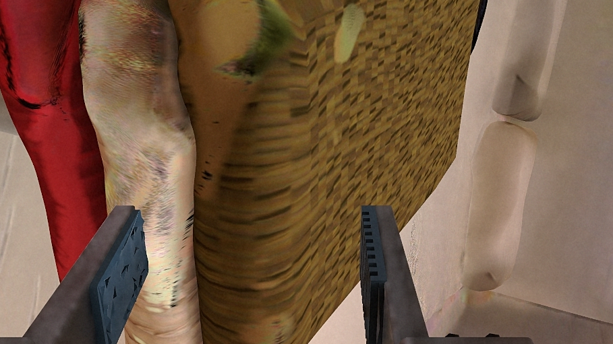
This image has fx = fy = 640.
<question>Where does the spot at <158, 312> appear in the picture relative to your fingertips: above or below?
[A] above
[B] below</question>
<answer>[B] below</answer>
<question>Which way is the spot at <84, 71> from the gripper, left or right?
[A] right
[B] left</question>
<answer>[B] left</answer>
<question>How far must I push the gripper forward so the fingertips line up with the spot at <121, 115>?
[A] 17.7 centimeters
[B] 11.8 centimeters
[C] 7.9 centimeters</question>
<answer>[B] 11.8 centimeters</answer>
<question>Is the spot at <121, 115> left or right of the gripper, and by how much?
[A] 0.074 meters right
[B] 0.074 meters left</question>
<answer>[B] 0.074 meters left</answer>
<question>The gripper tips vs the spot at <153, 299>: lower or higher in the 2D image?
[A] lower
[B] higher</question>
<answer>[B] higher</answer>
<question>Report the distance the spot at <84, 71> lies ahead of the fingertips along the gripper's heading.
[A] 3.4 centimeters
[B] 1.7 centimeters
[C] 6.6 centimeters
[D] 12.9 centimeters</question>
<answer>[D] 12.9 centimeters</answer>
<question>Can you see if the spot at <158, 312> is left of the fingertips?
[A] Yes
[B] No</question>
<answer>[A] Yes</answer>
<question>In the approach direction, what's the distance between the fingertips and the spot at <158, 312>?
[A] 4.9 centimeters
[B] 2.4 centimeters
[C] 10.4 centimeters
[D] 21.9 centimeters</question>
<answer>[C] 10.4 centimeters</answer>
